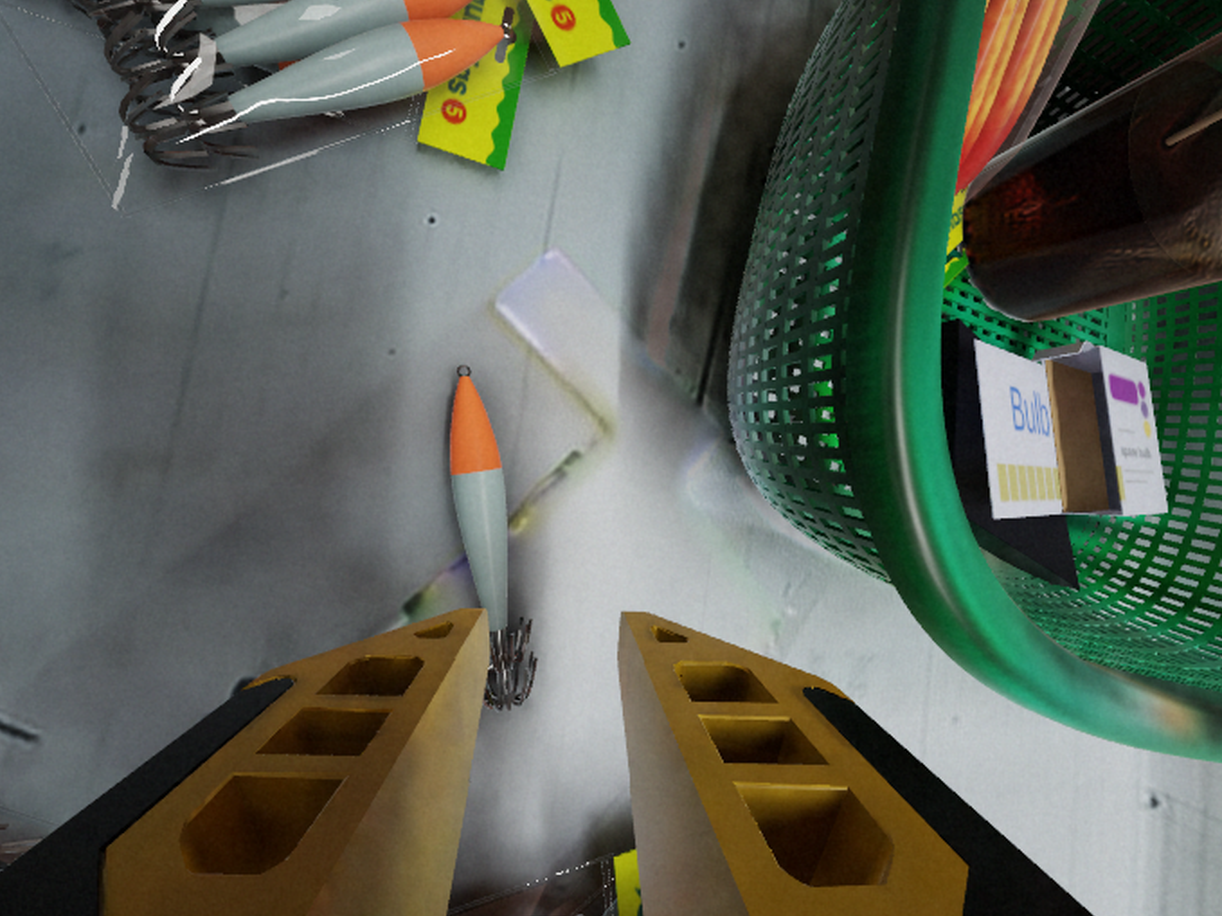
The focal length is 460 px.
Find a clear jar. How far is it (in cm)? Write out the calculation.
Pixel: (1122, 218)
Edges: (1089, 104), (1190, 287)
Apparent span = sqrt((1190 - 1089)^2 + (287 - 104)^2) = 209 px
Real span ≈ 8.0 cm
Depth = focal length * real span / apparent span = 460 * 8.0 / 209 = 17.6 cm
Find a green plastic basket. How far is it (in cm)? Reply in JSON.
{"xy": [902, 279], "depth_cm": 8.4}
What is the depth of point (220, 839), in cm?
4.3
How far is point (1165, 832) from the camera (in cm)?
23.1
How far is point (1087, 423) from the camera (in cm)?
22.4
